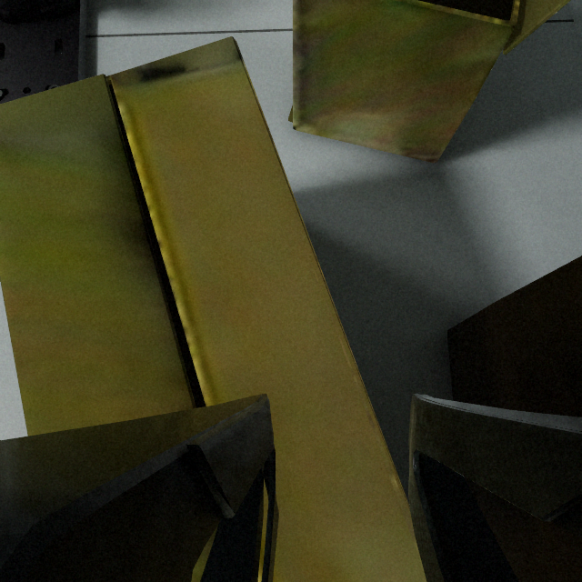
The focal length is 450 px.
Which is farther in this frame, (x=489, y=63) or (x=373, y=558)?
(x=489, y=63)

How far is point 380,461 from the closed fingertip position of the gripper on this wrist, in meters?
0.054

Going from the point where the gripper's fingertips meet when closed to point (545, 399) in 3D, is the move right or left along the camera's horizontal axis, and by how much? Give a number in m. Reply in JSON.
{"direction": "right", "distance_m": 0.088}

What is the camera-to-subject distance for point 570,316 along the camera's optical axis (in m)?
0.158

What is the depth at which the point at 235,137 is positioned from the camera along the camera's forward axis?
0.161m

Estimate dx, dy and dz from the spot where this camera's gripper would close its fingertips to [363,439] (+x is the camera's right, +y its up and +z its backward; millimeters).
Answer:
(13, -18, -47)

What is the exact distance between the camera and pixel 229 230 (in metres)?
0.153

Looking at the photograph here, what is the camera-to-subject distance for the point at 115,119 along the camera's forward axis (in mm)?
163

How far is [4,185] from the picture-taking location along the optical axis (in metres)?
0.156

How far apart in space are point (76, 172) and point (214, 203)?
1.95 inches

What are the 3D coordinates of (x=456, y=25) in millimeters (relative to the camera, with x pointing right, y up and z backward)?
(77, 124, -210)

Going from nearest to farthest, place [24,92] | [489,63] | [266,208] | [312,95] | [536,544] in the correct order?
[266,208]
[536,544]
[489,63]
[312,95]
[24,92]

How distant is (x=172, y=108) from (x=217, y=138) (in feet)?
0.070

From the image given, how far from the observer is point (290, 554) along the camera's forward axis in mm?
129

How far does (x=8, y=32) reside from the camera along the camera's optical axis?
32.4 centimetres

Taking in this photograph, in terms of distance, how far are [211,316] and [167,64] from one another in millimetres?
99

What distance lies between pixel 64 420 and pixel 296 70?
222 millimetres

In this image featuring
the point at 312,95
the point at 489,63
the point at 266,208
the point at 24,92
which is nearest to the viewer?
the point at 266,208

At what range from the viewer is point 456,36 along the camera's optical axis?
21.5cm

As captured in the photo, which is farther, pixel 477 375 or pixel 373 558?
pixel 477 375

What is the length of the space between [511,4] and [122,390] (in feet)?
0.774

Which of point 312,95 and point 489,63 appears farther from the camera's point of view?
point 312,95

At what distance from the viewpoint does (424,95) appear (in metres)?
0.255

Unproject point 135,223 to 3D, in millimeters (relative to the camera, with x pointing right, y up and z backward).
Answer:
(-52, 23, -152)

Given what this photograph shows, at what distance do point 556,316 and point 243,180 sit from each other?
0.125m

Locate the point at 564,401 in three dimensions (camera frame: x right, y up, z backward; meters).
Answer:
(0.097, -0.039, -0.161)

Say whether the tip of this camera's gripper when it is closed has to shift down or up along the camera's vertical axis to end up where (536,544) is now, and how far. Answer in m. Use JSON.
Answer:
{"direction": "down", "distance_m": 0.072}
